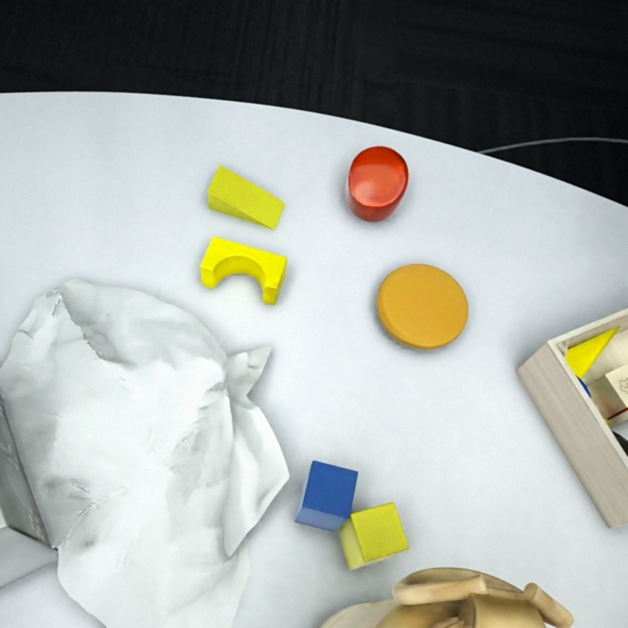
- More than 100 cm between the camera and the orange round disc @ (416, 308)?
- No.
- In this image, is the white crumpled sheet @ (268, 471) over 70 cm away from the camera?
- No.
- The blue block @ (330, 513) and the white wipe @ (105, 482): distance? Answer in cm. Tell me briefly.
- Best guess: 13.8 cm.
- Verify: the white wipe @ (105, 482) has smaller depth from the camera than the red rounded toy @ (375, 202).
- Yes.
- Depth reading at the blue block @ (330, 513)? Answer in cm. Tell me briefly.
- Roughly 40.2 cm.
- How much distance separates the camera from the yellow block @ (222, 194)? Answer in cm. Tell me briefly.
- Roughly 54.1 cm.
